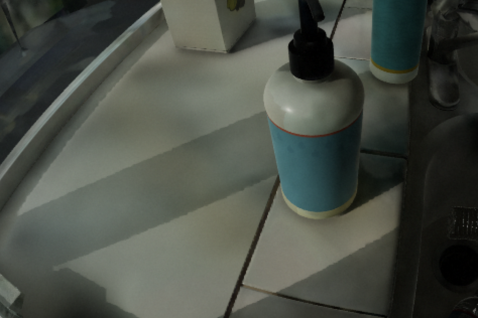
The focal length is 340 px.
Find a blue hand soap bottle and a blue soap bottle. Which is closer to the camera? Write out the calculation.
Blue hand soap bottle: pixel (323, 128), depth ≈ 19.8 cm
Blue soap bottle: pixel (394, 18), depth ≈ 33.0 cm
Depths: 19.8 < 33.0
Answer: blue hand soap bottle
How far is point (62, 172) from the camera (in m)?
0.337
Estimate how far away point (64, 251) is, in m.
0.264
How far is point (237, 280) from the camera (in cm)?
24.2
